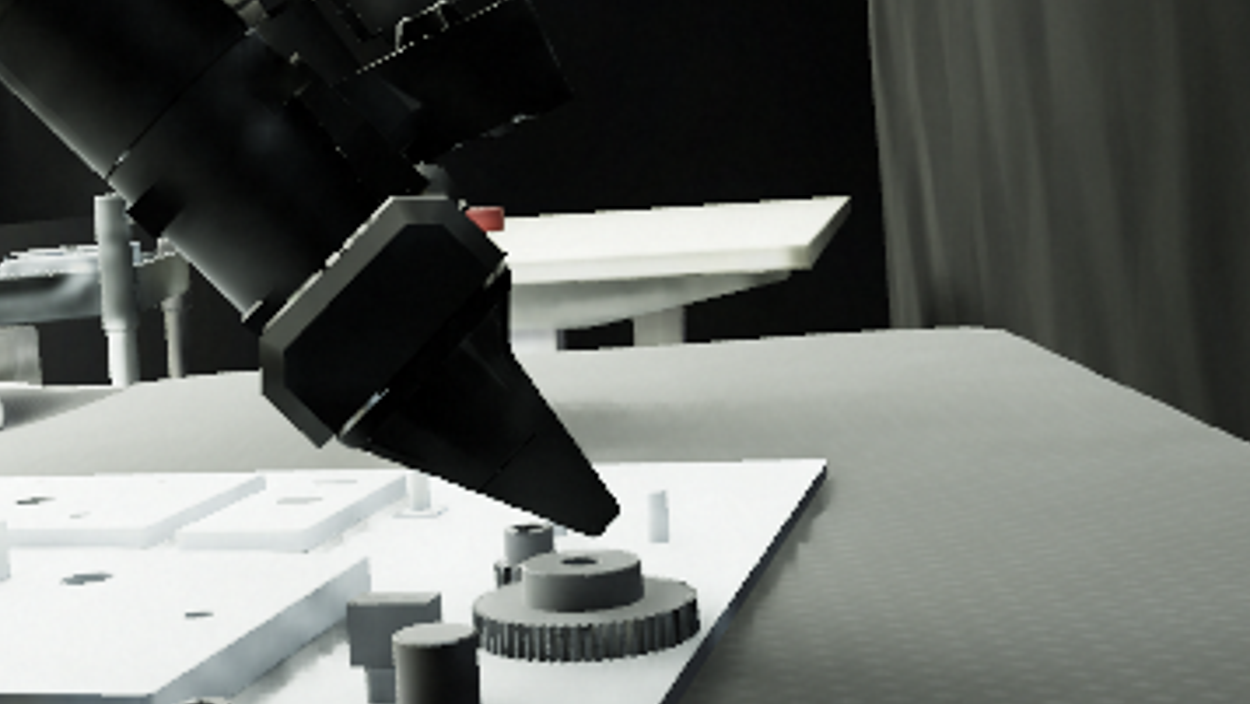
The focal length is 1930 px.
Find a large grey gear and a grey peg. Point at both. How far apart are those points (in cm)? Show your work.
Large grey gear: at (575, 597), depth: about 51.4 cm
Grey peg: at (453, 667), depth: about 36.4 cm
Difference in the image plane: about 3.5 cm
Depth difference = 51.4 - 36.4 = 15.0 cm
Distance = sqrt(difference in the image plane^2 + depth difference^2) = sqrt(3.5^2 + 15.0^2) = 15.4 cm
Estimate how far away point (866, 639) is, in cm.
52.9
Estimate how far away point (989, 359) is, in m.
1.125
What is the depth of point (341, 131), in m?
0.494
